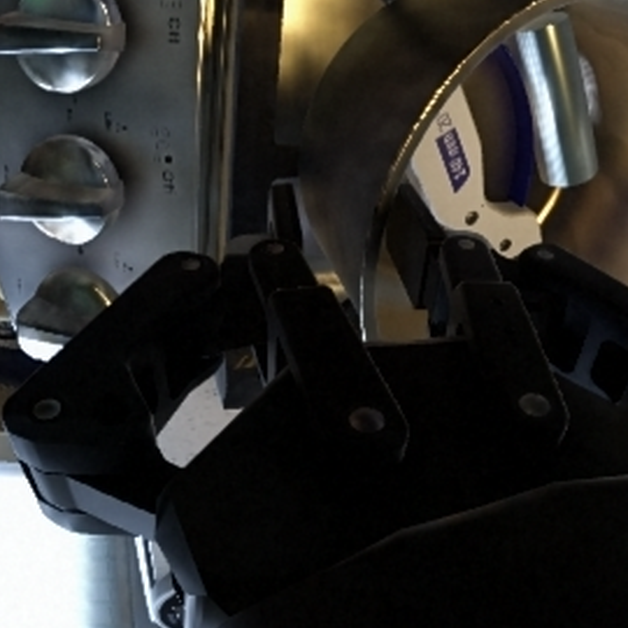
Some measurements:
nearest pick (the range knob at [70, 12], the spot at pixel [56, 175]) = range knob at [70, 12]
sensor-to-spot at pixel [508, 70] distance (centimetres) = 22.7
which nearer the spot at pixel [340, 91] or the spot at pixel [208, 466] = spot at pixel [208, 466]
